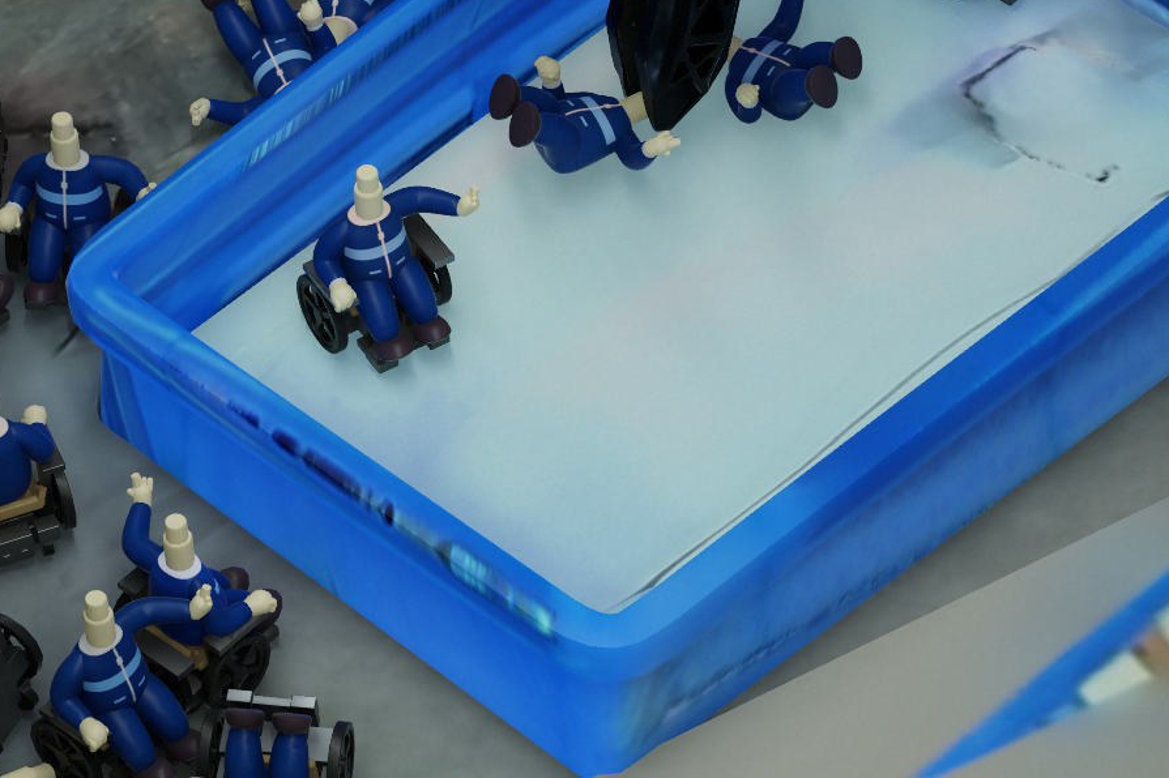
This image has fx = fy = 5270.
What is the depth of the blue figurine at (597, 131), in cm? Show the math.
True span ≈ 5.5 cm
Edge pixels: (491, 91), (659, 155)
Span in pixels = sqrt((659 - 491)^2 + (155 - 91)^2) = 180 px
Depth = focal length * true span / span in pixels = 5270 * 5.5 / 180 = 161.0 cm
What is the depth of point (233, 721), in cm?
144.7
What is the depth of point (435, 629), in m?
1.504
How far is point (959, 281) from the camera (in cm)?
160.9
